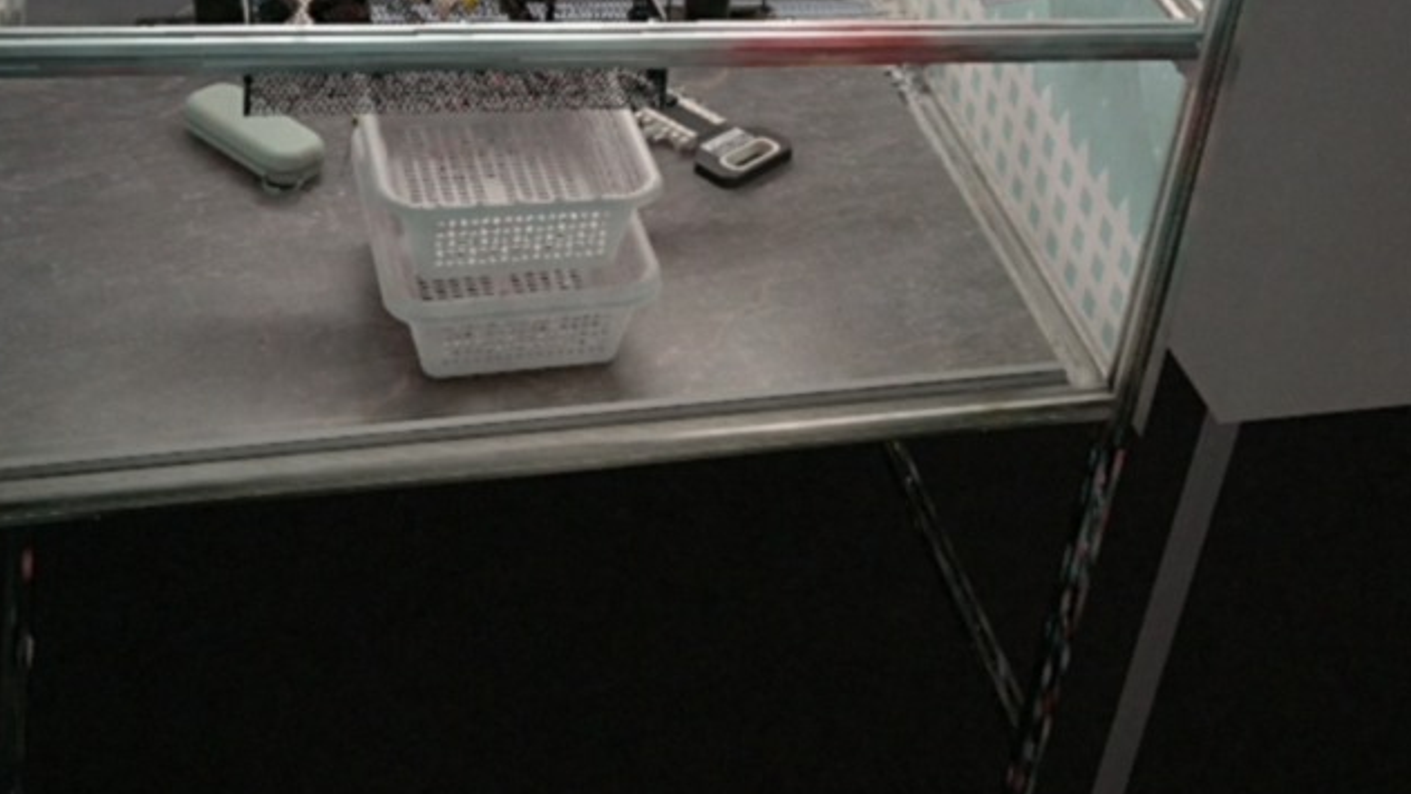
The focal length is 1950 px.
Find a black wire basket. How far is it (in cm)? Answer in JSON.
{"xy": [654, 90], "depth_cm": 174.3}
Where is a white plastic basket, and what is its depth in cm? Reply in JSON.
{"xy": [600, 204], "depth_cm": 184.5}
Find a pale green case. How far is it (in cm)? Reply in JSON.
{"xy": [220, 121], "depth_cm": 219.5}
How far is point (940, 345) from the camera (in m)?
2.114
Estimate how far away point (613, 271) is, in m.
2.037
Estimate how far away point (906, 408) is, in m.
2.068
